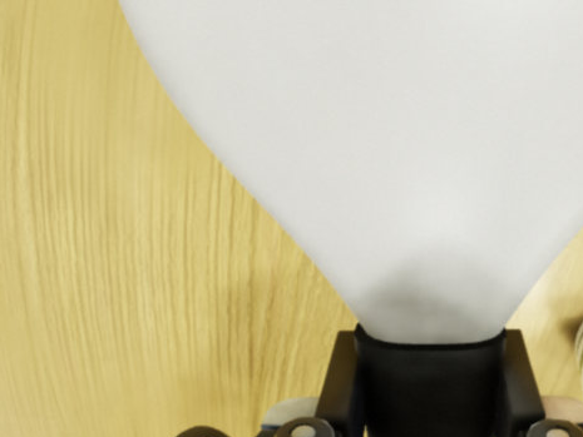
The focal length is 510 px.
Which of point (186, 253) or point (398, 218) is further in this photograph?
point (186, 253)

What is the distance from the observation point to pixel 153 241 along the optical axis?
308 mm

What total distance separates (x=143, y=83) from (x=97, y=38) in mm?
45

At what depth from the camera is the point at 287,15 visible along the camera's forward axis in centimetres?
9.4

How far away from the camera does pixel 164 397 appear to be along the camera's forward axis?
34.7 cm

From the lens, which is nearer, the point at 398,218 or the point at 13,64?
the point at 398,218

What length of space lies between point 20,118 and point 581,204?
0.335 m

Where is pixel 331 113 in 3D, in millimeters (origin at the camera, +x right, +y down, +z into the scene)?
(7, -20, 98)

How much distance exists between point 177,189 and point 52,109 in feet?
0.347

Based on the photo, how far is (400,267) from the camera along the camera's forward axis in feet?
0.339

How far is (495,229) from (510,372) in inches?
1.30

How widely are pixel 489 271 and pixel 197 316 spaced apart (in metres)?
0.244

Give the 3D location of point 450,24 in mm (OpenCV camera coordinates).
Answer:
(27, -37, 86)

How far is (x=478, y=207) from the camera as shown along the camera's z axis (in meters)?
0.096

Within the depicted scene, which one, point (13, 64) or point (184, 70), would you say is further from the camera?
point (13, 64)

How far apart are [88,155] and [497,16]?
0.899 feet

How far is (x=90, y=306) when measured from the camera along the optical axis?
0.340m

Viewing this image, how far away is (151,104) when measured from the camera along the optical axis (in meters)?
0.282

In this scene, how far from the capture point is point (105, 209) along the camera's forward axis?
0.312m

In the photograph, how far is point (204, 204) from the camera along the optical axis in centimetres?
29.1

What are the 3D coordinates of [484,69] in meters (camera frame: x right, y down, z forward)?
(0.034, -0.029, 0.088)
